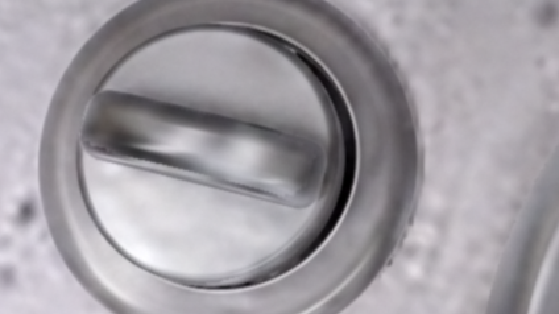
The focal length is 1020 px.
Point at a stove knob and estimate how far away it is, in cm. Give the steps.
Pixel: (245, 165)
Opposite edges: (75, 155), (345, 155)
Apparent size = 345 - 75 = 270 px
True size ≈ 3.6 cm
Depth = focal length × true size / apparent size = 1020 × 3.6 / 270 = 13.6 cm
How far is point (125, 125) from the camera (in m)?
0.130
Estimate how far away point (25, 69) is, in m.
0.152
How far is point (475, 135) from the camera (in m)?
0.151
